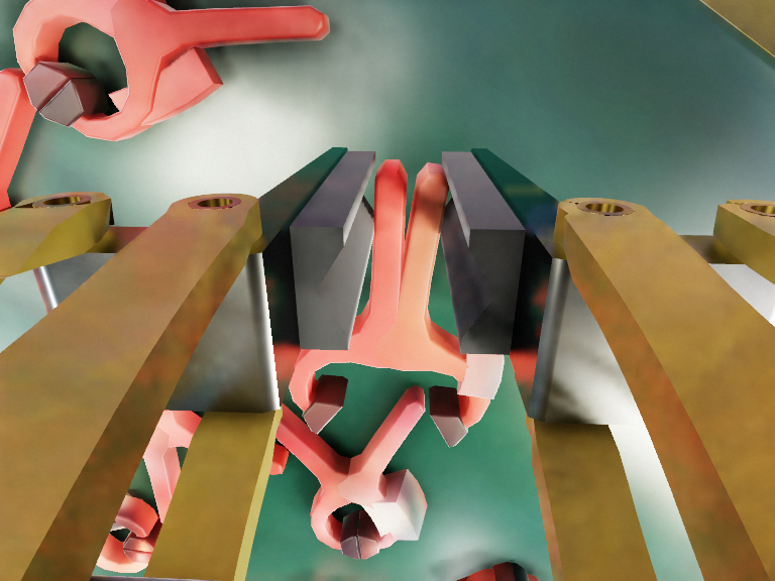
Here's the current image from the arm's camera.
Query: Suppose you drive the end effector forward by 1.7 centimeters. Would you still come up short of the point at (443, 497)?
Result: Yes.
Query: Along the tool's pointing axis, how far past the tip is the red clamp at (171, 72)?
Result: 2.7 centimeters.
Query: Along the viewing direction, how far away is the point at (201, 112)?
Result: 16.1 centimeters.
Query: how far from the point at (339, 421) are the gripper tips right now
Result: 12.2 centimeters.
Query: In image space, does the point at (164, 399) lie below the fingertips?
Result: Yes.
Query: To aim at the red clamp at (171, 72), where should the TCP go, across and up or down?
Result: Left by 7.2 centimeters, up by 2.9 centimeters.
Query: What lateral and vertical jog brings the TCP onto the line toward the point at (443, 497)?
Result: Right by 1.9 centimeters, down by 15.6 centimeters.
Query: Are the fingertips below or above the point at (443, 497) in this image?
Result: Above.
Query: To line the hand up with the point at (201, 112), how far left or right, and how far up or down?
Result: Left by 7.0 centimeters, up by 1.6 centimeters.
